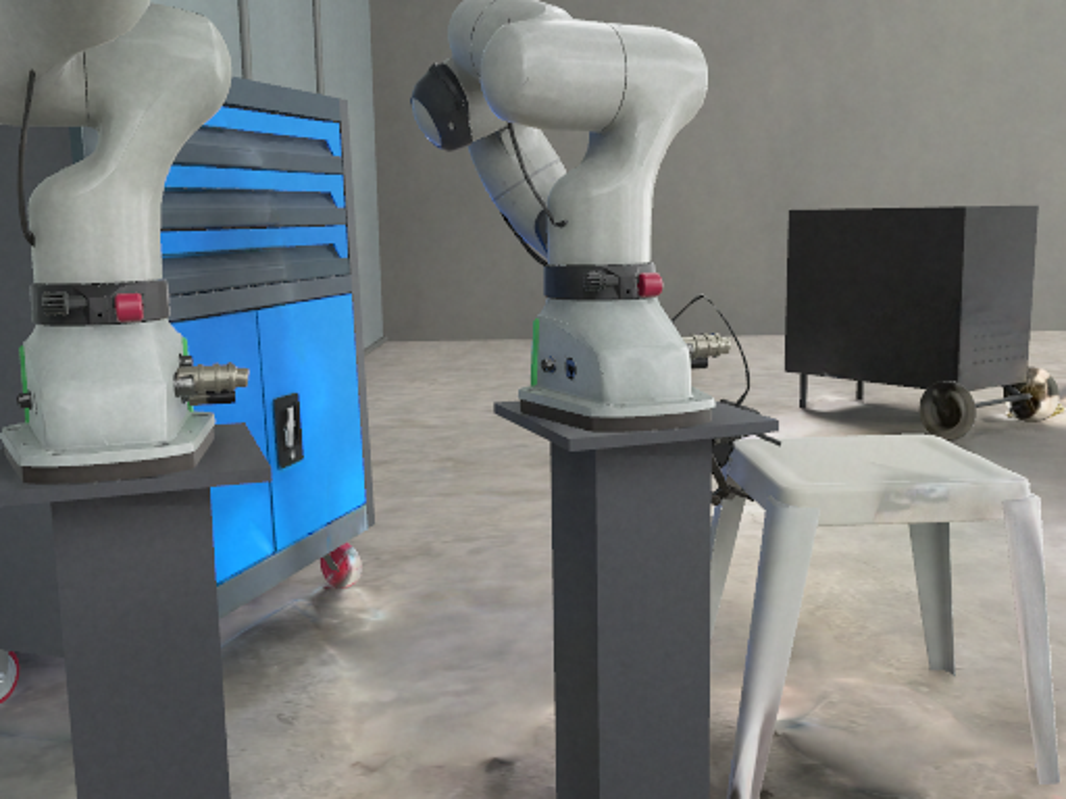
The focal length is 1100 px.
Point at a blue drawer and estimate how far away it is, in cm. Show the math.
Location: (302, 200)
Opposite edges: (252, 170), (252, 226)
Span in the image = 226 - 170 = 56 px
Actual span ≈ 9.5 cm
Distance from the camera = focal length * actual span / span in the image = 1100 * 9.5 / 56 = 186.6 cm
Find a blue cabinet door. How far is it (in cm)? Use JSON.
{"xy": [305, 383], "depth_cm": 205.6}
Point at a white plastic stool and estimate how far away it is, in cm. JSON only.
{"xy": [844, 481], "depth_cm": 145.6}
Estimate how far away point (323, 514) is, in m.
2.131
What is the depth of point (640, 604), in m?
1.143
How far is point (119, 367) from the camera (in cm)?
93.0
